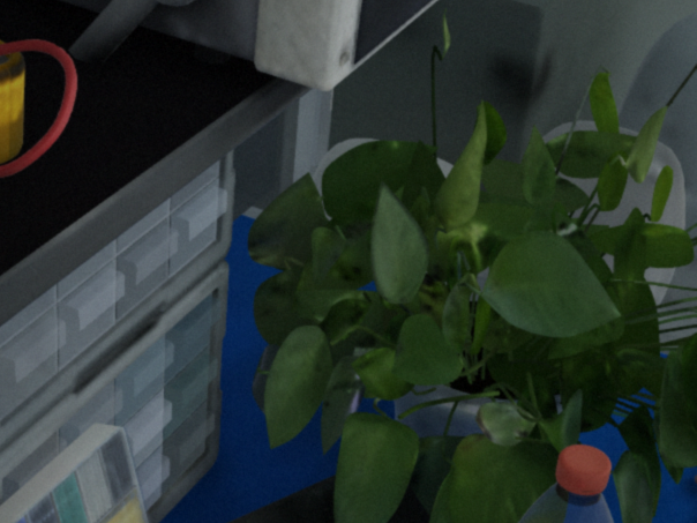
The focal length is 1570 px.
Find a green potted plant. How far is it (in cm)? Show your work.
Position in the image: (547, 345)
Edges: (253, 303), (675, 303)
Size in pixels = 675 - 253 = 422 px
True size: about 29.0 cm
Distance from the camera = focal length * true size / size in pixels = 1570 * 29.0 / 422 = 107.9 cm
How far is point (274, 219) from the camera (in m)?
1.123
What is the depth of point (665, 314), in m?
1.029
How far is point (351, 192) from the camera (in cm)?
114.1
